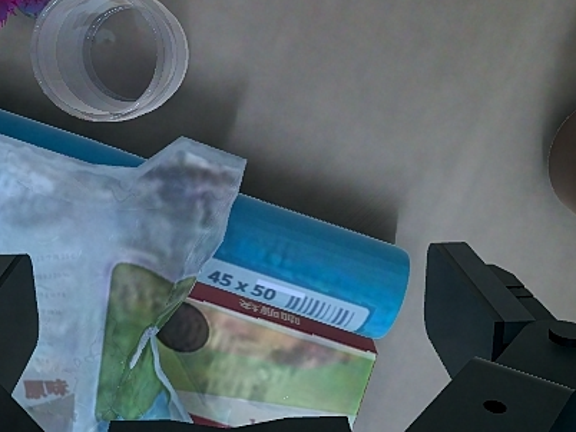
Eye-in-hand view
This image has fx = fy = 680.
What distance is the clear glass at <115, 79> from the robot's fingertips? roughly 17 centimetres
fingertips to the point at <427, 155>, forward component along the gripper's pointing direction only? roughly 16 centimetres
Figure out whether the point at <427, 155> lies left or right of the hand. right
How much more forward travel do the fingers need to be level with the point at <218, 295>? roughly 14 centimetres
